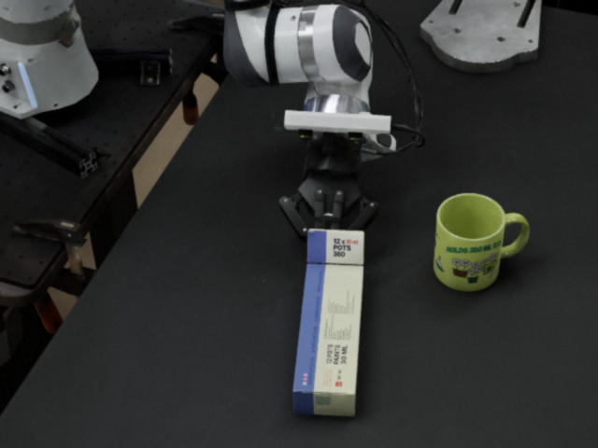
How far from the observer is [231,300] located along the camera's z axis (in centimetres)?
157.0

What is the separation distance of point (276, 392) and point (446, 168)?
458 millimetres

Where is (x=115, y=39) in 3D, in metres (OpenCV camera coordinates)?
(-0.292, -0.293, 1.951)

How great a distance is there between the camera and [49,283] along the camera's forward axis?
161.2 centimetres

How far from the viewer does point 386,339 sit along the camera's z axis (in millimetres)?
1518

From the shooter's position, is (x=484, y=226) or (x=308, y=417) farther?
(x=484, y=226)

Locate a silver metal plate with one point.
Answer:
(500, 21)

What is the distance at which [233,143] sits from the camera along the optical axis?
1789 millimetres

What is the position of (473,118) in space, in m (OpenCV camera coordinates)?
(0.258, -0.157, 1.816)

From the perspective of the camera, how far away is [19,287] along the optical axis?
158.4cm

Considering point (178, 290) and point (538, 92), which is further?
point (538, 92)

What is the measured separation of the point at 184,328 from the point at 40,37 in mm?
475

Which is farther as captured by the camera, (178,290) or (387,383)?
(178,290)

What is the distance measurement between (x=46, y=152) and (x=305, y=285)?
45.8cm

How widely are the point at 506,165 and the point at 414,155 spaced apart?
0.13 m

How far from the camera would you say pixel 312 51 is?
1532mm

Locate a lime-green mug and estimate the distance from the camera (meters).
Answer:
(457, 220), 1.590 meters

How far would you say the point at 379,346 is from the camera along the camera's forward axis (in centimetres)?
150.9

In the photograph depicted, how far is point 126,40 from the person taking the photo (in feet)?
6.39
